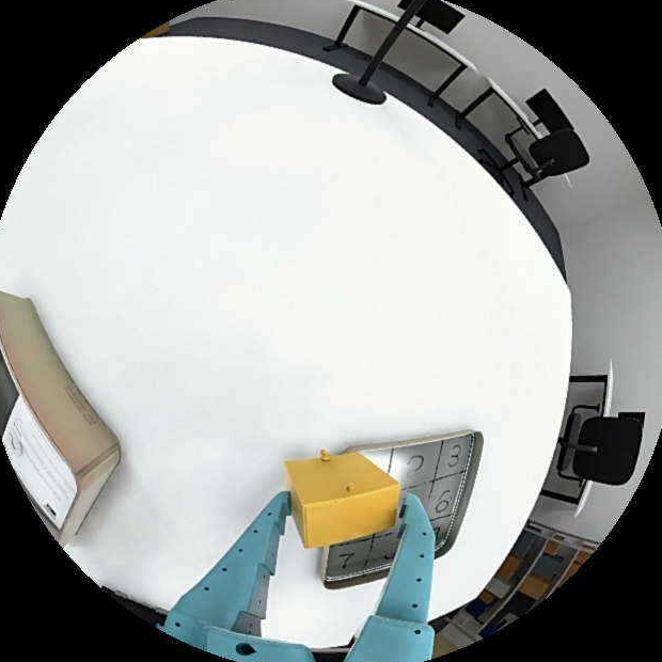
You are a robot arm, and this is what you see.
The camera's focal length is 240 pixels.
> Tell me how far it is between point (204,277) and the yellow block at (328,514). Measure in cm.
Approx. 15.8 cm
> how far away is the yellow block at (328,514) from the camera in this shot
Measure in cm.
Approx. 6.7 cm
> How far does the camera sit from point (289,258)? Measure in cm.
Approx. 17.1 cm
> Looking at this photo, what's the depth of point (488,454)? Measure in cm.
Approx. 23.3 cm
> Need the farther of point (123,468) and point (436,359) from the camera.
Point (436,359)
> Find the distance between point (204,277) and the camera. Measure in cm.
Approx. 14.9 cm
